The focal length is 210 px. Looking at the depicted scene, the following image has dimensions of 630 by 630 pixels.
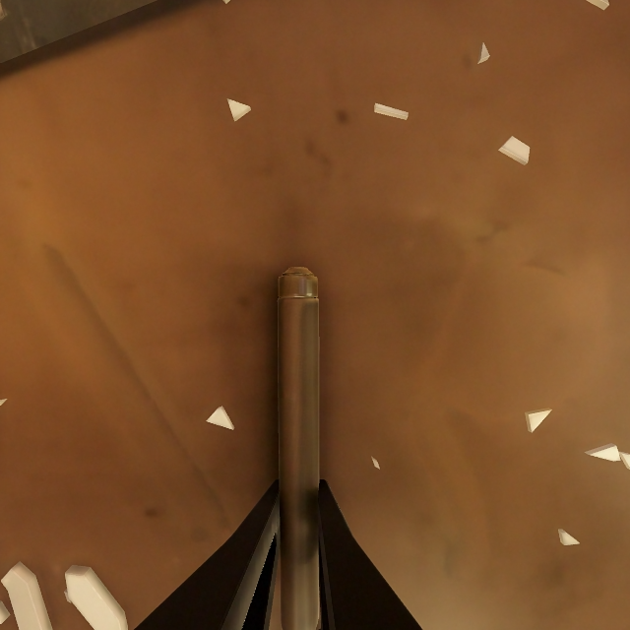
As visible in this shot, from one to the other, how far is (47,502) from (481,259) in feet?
0.653

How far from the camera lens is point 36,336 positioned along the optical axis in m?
0.083

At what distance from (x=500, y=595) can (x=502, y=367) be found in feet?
0.319

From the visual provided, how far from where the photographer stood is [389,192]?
0.256ft

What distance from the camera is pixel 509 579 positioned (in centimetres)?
8.8

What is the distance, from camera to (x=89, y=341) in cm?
8.3

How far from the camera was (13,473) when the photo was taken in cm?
8.7

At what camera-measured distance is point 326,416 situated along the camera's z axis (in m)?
0.084

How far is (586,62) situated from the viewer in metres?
0.074

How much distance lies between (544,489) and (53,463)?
19.9 centimetres

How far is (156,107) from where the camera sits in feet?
0.252

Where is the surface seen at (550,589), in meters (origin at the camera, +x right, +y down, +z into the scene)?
(0.098, 0.114, 0.089)

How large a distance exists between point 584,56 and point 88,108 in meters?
0.177

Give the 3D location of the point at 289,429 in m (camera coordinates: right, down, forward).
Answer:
(-0.008, 0.037, 0.069)
